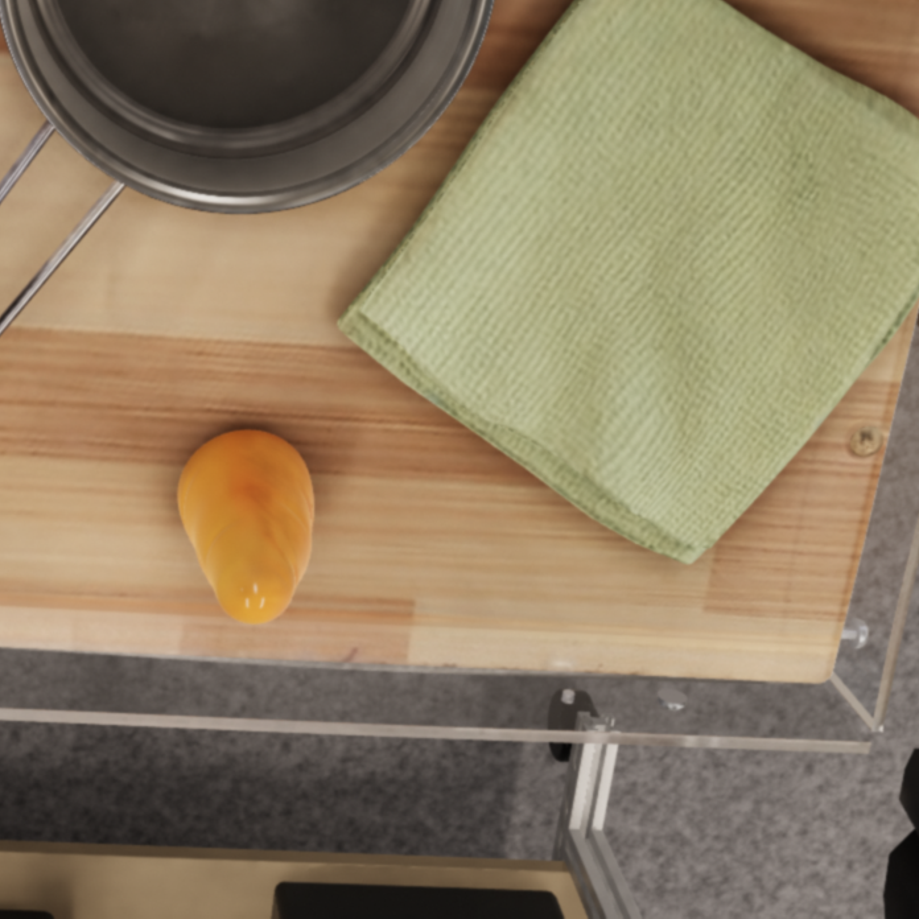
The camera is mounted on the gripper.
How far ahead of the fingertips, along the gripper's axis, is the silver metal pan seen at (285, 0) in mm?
around 292 mm
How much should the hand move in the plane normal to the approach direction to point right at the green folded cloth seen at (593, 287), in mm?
right 80 mm, then down 70 mm
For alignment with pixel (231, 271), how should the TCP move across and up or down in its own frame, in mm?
right 2 mm, then down 68 mm
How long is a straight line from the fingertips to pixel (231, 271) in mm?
around 299 mm
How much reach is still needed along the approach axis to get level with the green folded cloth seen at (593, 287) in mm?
around 287 mm
